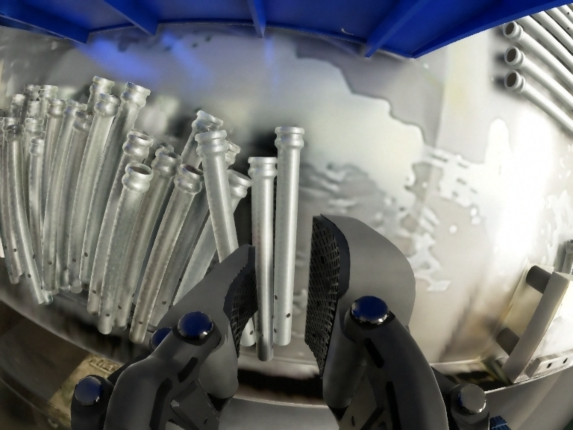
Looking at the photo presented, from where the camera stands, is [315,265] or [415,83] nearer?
[315,265]

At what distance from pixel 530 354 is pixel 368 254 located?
0.661 ft

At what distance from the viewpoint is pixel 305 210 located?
0.483 ft

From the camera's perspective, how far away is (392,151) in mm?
140

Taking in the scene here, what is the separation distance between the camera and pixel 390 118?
0.444 ft

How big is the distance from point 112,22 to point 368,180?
0.611 feet

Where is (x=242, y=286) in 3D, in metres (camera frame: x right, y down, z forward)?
(-0.013, 0.022, 0.079)

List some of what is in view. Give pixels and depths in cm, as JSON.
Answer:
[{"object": "rod", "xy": [16, 201], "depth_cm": 11.4}, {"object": "fixture plate", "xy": [542, 354], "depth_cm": 12.3}]

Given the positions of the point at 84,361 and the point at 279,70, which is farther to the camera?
the point at 84,361

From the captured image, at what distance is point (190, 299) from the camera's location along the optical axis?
0.231 feet

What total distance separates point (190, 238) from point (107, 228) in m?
0.05

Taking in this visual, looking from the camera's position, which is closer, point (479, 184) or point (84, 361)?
point (479, 184)

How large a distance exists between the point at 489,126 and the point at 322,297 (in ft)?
0.52

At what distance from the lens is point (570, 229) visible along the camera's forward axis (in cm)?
14.9

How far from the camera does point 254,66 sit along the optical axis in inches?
5.12

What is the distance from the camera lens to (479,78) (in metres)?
0.13

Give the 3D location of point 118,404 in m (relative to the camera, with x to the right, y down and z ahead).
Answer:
(-0.026, 0.029, 0.028)

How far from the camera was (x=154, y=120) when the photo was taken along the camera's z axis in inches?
5.36
